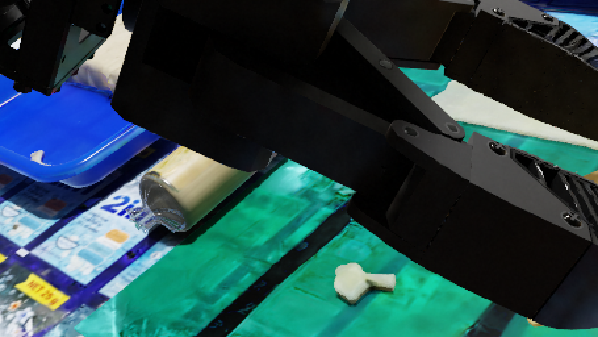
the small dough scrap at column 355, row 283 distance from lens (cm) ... 43.3
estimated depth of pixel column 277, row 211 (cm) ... 51.5
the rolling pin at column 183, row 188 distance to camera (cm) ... 50.3
